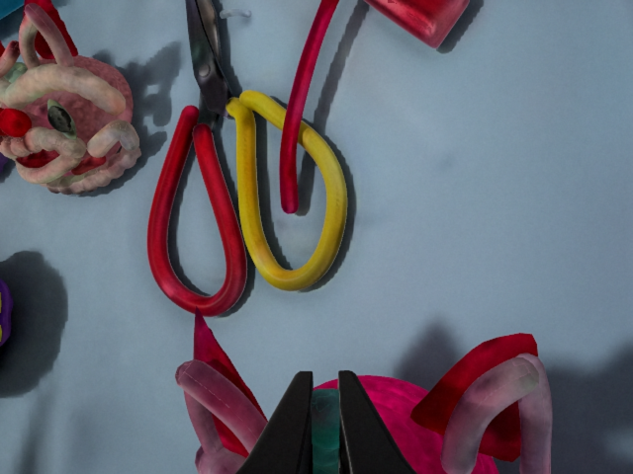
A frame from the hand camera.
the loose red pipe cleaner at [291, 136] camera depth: 20 cm
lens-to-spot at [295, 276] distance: 19 cm
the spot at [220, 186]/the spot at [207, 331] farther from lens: the spot at [220, 186]
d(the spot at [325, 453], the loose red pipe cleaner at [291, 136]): 13 cm
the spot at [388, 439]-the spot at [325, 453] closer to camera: the spot at [388, 439]
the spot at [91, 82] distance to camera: 23 cm
